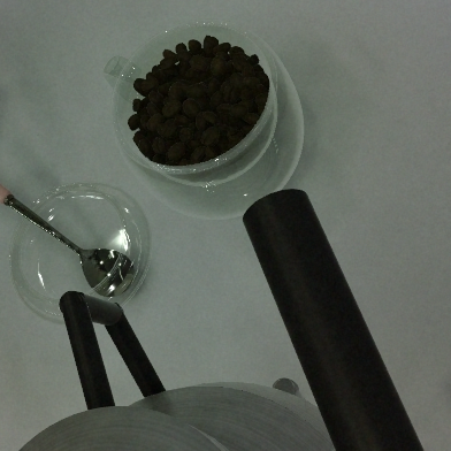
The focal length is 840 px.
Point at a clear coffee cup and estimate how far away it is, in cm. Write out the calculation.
Pixel: (185, 192)
Edges: (126, 163), (289, 75)
Span in pixels = √((289 − 126)² + (163 − 75)²) = 185 px
Physical span ≈ 9.2 cm
Depth = focal length × physical span ÷ span in pixels = 840 × 9.2 ÷ 185 = 41.8 cm
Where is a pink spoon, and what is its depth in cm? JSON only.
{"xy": [96, 260], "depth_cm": 48.7}
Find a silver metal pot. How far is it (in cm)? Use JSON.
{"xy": [299, 244], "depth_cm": 14.6}
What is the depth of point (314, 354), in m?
0.139
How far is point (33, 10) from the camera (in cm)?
59.3
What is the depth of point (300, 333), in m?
0.142
